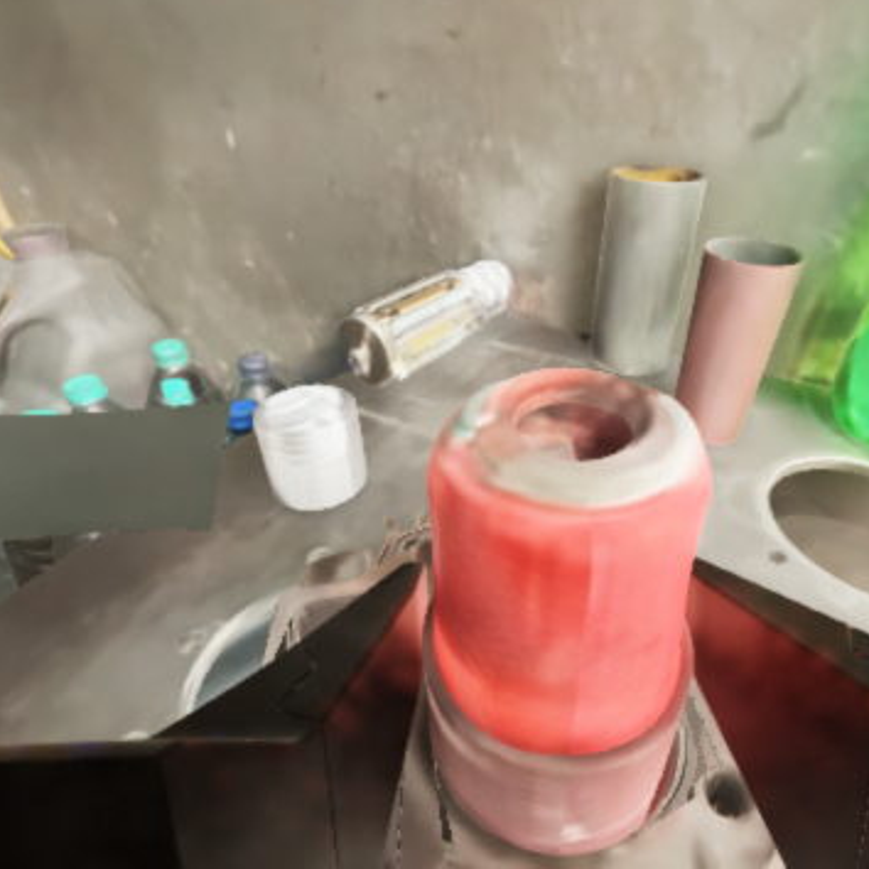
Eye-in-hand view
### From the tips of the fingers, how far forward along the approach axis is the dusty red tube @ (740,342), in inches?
6.5 inches.

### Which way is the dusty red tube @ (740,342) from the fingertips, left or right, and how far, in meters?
0.112 meters right.

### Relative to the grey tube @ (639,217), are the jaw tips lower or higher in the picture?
Lower.

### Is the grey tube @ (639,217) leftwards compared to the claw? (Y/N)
N.

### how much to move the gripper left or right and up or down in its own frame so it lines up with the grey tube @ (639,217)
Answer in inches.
3.0 inches right; 3.6 inches up.

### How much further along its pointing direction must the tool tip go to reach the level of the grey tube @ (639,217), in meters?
0.226 meters.

